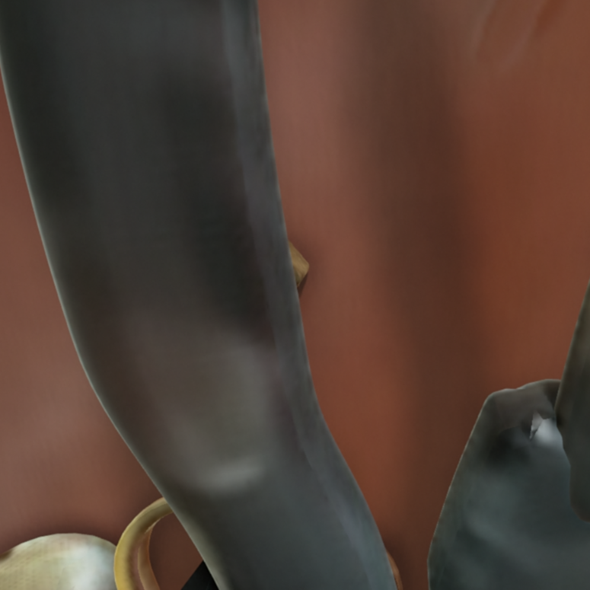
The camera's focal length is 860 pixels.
closest to claw, the surface at <87, 557> or the surface at <125, 575> - the surface at <125, 575>
